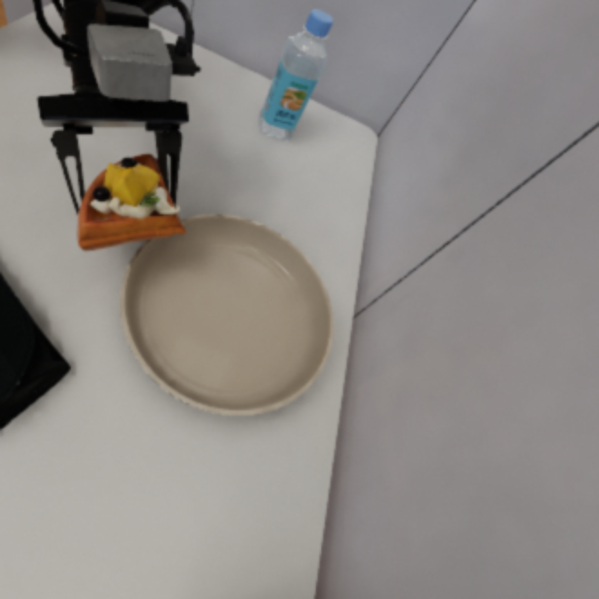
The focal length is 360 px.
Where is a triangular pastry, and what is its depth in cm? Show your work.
Pixel: (144, 215)
Endpoints: (79, 209), (168, 193)
Span in the image = sqrt((168 - 79)^2 + (209 - 193)^2) = 90 px
Real span ≈ 7.1 cm
Depth = focal length * real span / span in the image = 360 * 7.1 / 90 = 28.4 cm
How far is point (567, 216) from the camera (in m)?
0.213
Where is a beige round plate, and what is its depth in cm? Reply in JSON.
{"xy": [265, 298], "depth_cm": 39.6}
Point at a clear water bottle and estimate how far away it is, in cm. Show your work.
Pixel: (285, 86)
Endpoints: (266, 136), (315, 36)
Span in the image = sqrt((315 - 266)^2 + (136 - 36)^2) = 111 px
Real span ≈ 14.7 cm
Depth = focal length * real span / span in the image = 360 * 14.7 / 111 = 47.7 cm
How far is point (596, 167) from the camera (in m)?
0.209
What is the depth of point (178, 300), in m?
0.364
